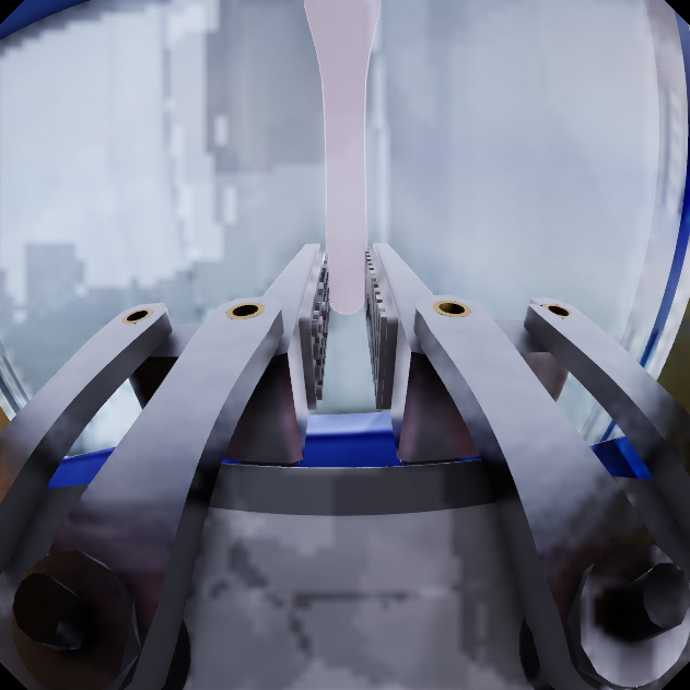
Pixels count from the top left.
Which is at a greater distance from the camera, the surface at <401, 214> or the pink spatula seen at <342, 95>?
the surface at <401, 214>
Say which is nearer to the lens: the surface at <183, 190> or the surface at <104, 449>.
the surface at <183, 190>
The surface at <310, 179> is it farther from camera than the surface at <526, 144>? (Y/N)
Y
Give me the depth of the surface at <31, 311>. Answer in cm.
9.8 centimetres
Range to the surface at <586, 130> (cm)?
6.9 centimetres
